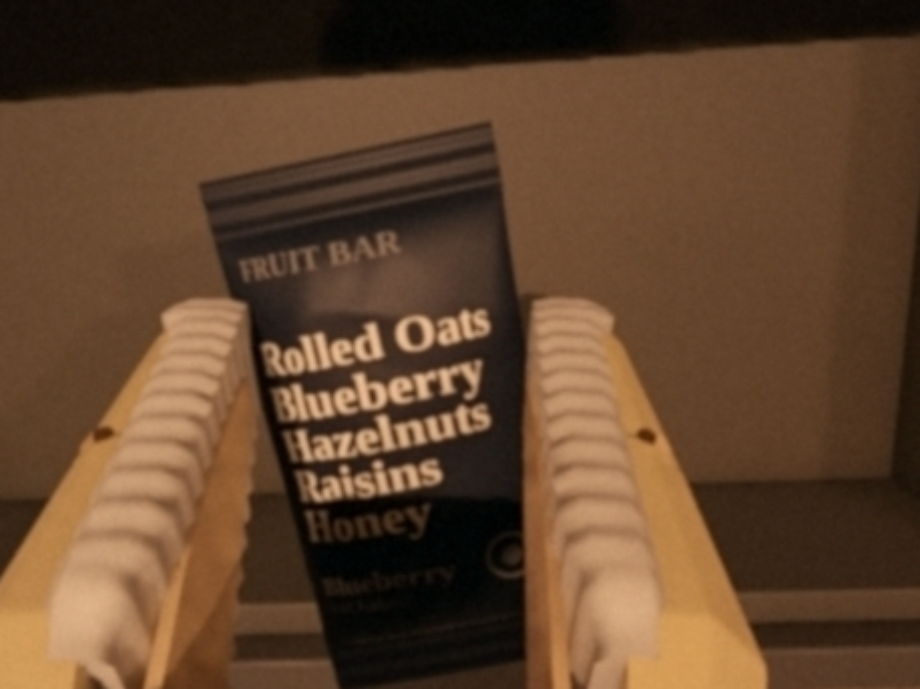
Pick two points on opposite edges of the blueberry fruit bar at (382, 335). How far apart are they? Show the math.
Real size ≈ 12.6 cm
Edges: (344, 152), (454, 672)
Size in the image = √((454 - 344)² + (672 - 152)²) = 532 px
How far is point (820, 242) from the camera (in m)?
0.339
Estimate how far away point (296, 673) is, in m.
0.266
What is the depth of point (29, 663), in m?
0.077
